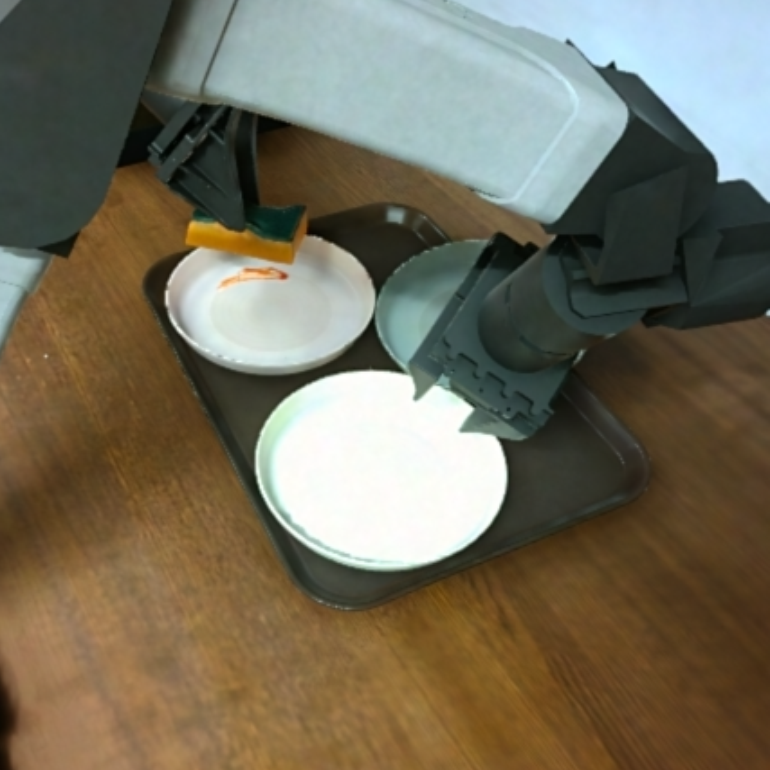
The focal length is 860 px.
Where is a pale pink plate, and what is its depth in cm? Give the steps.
Position in the image: (284, 336)
Edge pixels: (171, 319), (375, 295)
Apparent size = √((375 − 171)² + (319 − 295)²) = 205 px
True size ≈ 18.3 cm
Distance = focal length × true size ÷ apparent size = 860 × 18.3 ÷ 205 = 76.8 cm
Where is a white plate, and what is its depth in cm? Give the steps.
Position in the image: (359, 507)
Edge pixels: (256, 470), (506, 470)
Apparent size = 506 − 256 = 250 px
True size ≈ 18.6 cm
Distance = focal length × true size ÷ apparent size = 860 × 18.6 ÷ 250 = 64.0 cm
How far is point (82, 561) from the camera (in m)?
0.599
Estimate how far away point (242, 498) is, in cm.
63.9
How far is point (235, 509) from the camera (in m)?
0.633
